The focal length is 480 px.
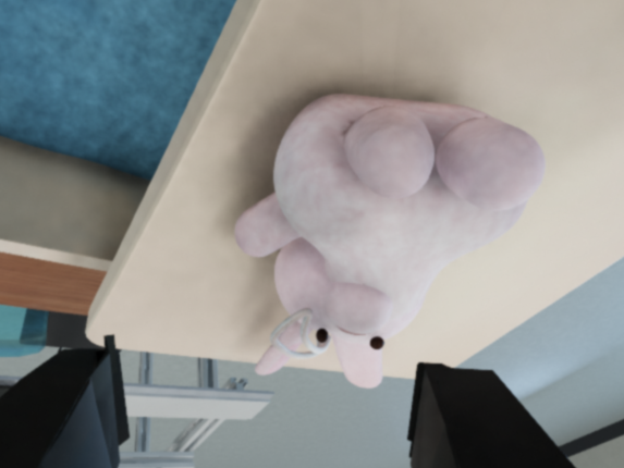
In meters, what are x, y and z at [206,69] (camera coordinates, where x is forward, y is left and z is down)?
(0.092, 0.020, -0.032)

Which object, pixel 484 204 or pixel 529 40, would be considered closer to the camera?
pixel 484 204

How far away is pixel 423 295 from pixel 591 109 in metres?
0.056

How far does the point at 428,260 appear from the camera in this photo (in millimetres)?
91

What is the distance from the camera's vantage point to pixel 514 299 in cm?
17.4

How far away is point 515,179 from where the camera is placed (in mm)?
64

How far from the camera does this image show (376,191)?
6.7 cm

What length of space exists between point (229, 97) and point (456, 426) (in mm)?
66

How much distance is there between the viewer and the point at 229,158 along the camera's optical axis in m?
0.099

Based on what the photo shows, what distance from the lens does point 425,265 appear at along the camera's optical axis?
0.093 meters

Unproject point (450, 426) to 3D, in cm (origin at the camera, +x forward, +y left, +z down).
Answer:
(6.5, -1.8, 2.6)

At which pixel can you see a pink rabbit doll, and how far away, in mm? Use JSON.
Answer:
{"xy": [362, 194], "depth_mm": 77}

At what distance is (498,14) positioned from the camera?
8.6 cm

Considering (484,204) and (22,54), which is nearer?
(484,204)

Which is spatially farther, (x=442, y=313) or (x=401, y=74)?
(x=442, y=313)

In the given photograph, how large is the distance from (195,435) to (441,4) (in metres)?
0.584

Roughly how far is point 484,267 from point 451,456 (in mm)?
100

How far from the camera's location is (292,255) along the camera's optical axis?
110mm
